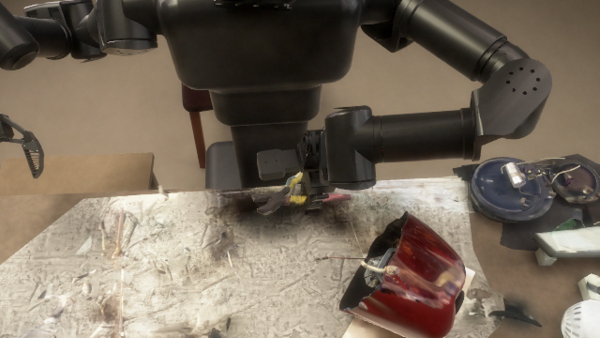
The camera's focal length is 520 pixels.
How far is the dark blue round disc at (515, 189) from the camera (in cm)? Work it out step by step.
Real size ≈ 17.7 cm
Edges: (468, 189), (553, 190)
Size in the image = √((553 − 468)² + (190 − 189)²) = 85 px
Depth = focal length × real size ÷ size in the image = 520 × 17.7 ÷ 85 = 108.3 cm
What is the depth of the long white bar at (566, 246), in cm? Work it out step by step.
Real size ≈ 5.3 cm
Edges: (565, 230), (568, 257)
Size in the image = √((568 − 565)² + (257 − 230)²) = 27 px
Depth = focal length × real size ÷ size in the image = 520 × 5.3 ÷ 27 = 102.1 cm
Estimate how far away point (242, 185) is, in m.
1.38
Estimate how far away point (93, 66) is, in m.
2.38
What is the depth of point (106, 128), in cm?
218.8
